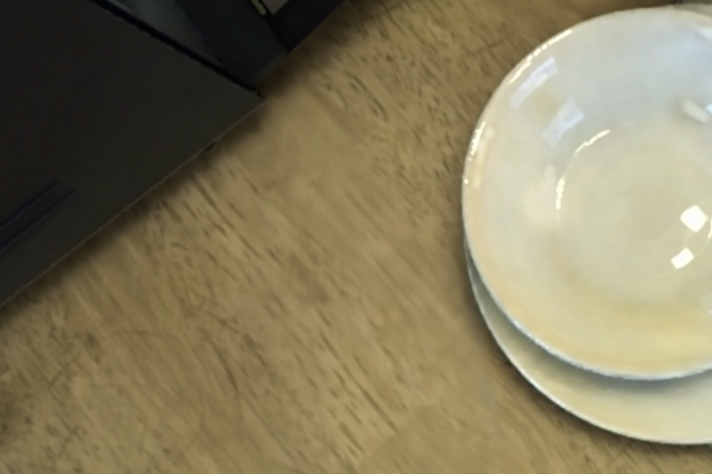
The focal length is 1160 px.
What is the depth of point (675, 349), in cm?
42.4
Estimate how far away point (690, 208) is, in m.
0.452
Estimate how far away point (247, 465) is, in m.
0.474
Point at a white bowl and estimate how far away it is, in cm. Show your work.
Position in the image: (633, 144)
Edges: (651, 8), (651, 378)
Span in pixels = 378 − 8 = 370 px
Real span ≈ 13.7 cm
Depth = focal length × real span / span in pixels = 1160 × 13.7 / 370 = 43.0 cm
